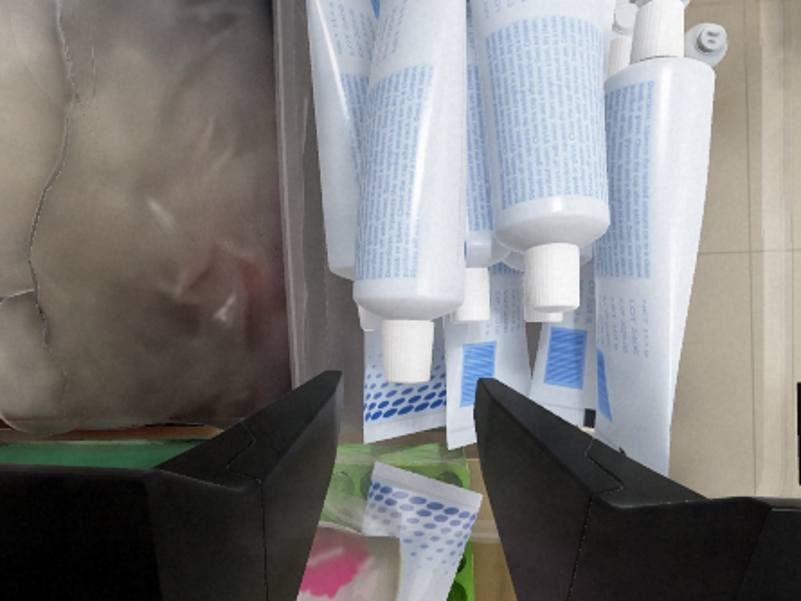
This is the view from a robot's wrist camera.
Query: Do we move right or left to line up with pixel (125, 229)?
Result: left
Query: How far would the fingers have to move in a straight line to touch the white tube located at (414, 152) in cm? Round it. Number only.
Result: 7
Query: What forward advance puts the fingertips level with pixel (647, 398) in cm? Round it. Number only.
Result: 4
Query: left/right + up/down from the gripper axis to pixel (647, 398)
[cm] Round it.
Result: right by 8, down by 2
